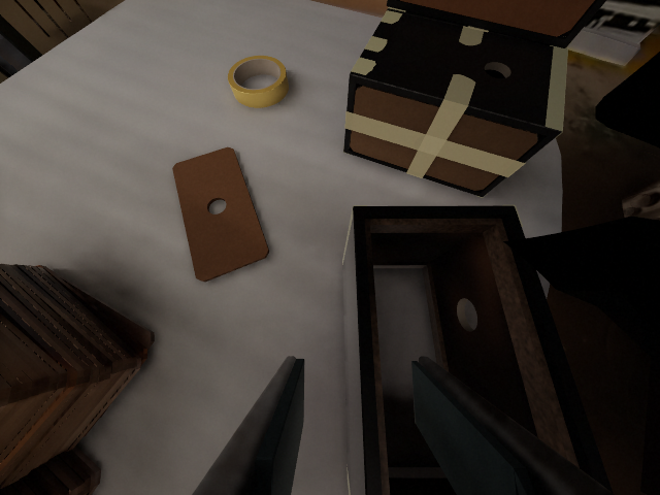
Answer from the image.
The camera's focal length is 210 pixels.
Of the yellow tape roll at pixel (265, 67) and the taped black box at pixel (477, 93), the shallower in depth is the taped black box.
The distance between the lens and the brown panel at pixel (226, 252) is twenty-six centimetres.
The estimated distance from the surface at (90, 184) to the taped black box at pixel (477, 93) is fifty-one centimetres.
